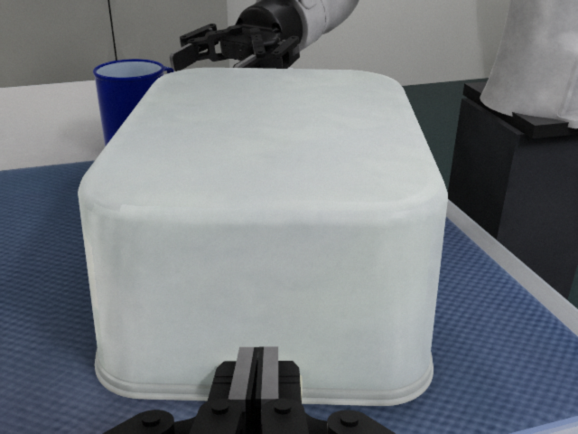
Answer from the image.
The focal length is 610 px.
- how about the white box @ (344, 205), is it farther than 21cm from the camera
Reply YES or NO.
- YES.
- Is the point at (270, 408) further away from the camera than the point at (352, 383)? Reply YES or NO.
- NO.
- How far is the point at (270, 408) from the point at (418, 260)? Give it in cm.
- 14.5cm.
- From the viewpoint of this shot, is the point at (15, 282) under 30cm away? Reply YES or NO.
- NO.
- Under 80cm from the camera, the point at (308, 117)? Reply YES or NO.
- YES.
- Tell me the distance from the viewpoint to the point at (527, 417). Give it in cm.
- 32.4cm.
- I need the actual distance from the point at (527, 417) to the white box @ (344, 205), not the on-screen one. Give it in cm.
- 15.5cm.
